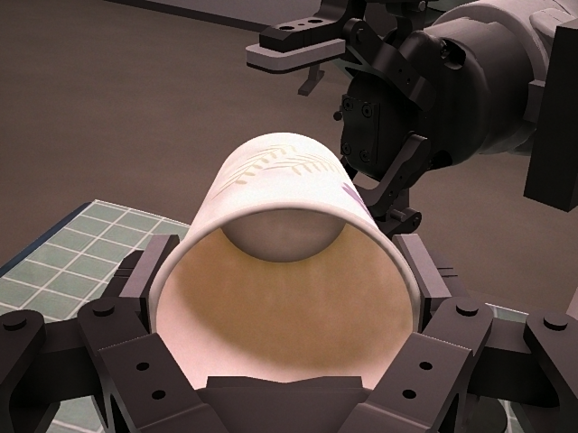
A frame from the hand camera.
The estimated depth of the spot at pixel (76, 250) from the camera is 706 mm.
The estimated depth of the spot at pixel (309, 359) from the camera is 194 mm.
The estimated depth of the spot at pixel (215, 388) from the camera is 121 mm.
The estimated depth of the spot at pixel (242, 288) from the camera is 219 mm.
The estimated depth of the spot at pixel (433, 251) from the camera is 180 mm.
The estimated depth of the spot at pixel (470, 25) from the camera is 325 mm.
